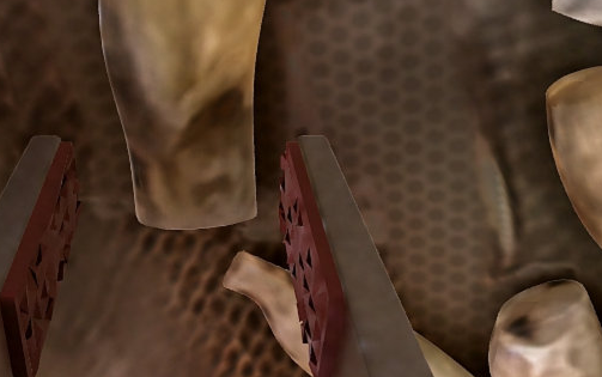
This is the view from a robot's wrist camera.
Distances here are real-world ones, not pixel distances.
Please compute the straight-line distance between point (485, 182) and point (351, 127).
3.4 centimetres
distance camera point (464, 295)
16.9 centimetres
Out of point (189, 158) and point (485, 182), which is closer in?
Point (189, 158)
